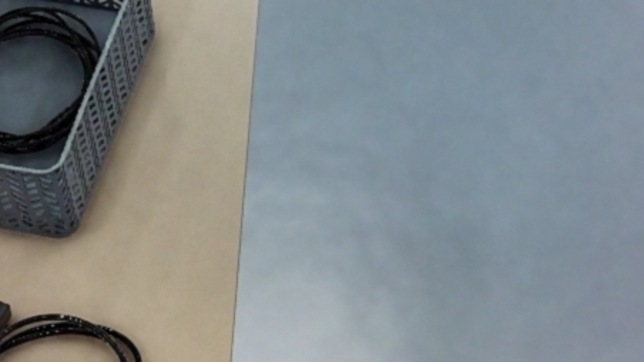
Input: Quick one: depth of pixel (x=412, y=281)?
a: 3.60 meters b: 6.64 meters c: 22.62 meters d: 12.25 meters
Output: a: 3.60 meters
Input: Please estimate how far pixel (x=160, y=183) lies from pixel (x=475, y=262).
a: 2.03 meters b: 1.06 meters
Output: b: 1.06 meters
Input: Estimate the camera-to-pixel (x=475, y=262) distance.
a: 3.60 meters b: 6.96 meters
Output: a: 3.60 meters
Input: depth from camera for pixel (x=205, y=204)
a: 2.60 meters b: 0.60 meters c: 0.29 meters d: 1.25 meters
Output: a: 2.60 meters
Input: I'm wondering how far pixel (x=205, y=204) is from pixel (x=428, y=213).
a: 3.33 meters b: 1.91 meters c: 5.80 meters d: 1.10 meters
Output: d: 1.10 meters
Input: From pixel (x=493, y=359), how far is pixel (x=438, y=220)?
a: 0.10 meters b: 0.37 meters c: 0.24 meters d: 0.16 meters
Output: c: 0.24 meters
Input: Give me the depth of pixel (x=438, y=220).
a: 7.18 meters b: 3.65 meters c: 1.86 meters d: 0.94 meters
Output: b: 3.65 meters
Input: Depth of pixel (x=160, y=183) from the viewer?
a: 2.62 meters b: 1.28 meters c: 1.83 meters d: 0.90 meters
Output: a: 2.62 meters
